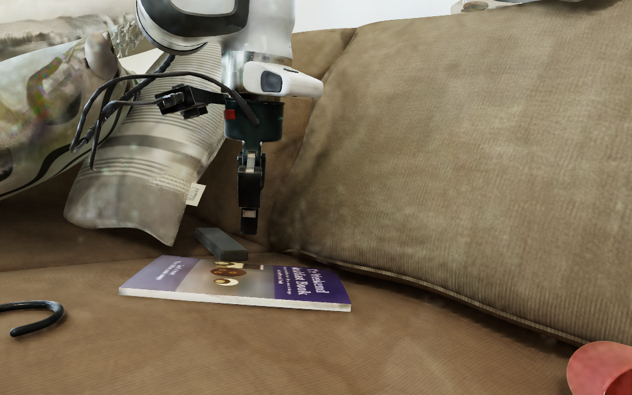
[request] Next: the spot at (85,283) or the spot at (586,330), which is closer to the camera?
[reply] the spot at (586,330)
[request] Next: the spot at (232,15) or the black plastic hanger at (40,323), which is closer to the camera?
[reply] the black plastic hanger at (40,323)
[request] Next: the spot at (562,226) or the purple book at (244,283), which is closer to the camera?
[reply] the spot at (562,226)
